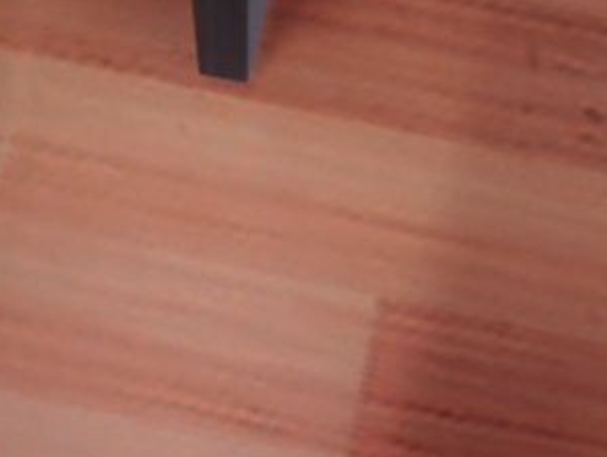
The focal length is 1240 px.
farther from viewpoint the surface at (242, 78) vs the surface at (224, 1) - the surface at (242, 78)
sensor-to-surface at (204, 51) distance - 8 inches
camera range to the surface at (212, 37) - 8 inches
